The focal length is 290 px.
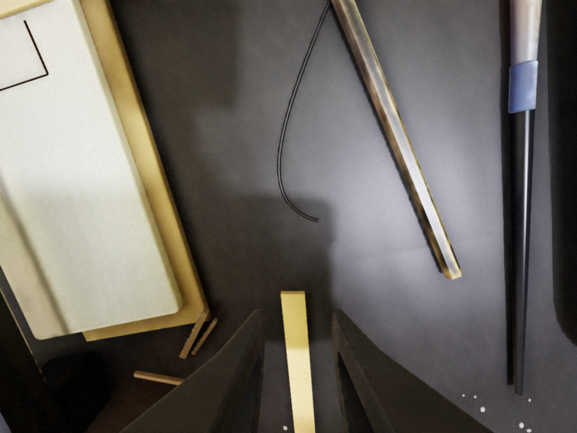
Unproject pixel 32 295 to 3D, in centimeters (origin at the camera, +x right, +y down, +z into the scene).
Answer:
(-11.6, 3.6, 13.3)

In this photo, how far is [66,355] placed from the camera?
0.155 meters

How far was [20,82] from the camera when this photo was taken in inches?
4.36

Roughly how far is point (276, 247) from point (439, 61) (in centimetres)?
9.8

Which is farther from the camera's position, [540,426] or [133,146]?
[540,426]

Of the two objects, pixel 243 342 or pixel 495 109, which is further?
pixel 495 109

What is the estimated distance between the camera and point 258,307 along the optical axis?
0.461 ft

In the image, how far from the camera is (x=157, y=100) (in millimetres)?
121

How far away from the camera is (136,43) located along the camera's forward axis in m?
0.116

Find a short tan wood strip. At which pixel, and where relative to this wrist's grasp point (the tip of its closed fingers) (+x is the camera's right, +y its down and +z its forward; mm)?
(294, 311), offset (-1, 4, 24)

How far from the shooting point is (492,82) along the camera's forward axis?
0.363 feet

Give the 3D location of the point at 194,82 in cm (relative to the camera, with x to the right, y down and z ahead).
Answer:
(-3.8, -5.4, 11.8)

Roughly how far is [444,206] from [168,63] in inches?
4.99

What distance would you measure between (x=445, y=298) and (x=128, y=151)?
15.0 cm

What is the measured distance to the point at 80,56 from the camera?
0.107 meters

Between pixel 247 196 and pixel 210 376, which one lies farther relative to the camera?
pixel 247 196

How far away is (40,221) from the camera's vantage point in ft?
0.408

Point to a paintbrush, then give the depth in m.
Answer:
[520,110], 0.106 m

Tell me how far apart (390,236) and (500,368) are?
86 millimetres
